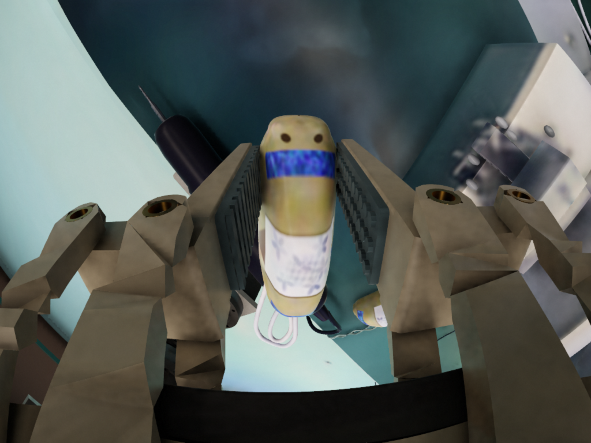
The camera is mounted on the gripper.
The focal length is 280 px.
Prompt: Find the depth of the spot at pixel (575, 296).
Response: 76 millimeters

Prompt: How far does the camera sit from the yellow oblong block @ (302, 238)?
Response: 85 millimeters

Prompt: which of the spot at pixel (320, 186) and the spot at pixel (446, 113) does the camera see from farther away
Response: the spot at pixel (446, 113)

Prompt: Which one's nearer, the spot at pixel (313, 84) or the spot at pixel (351, 17)?
Response: the spot at pixel (351, 17)

Prompt: Camera-to-spot at pixel (380, 90) range?
Response: 165 millimeters

Prompt: Depth to the spot at pixel (142, 14), please.
Response: 161 millimeters

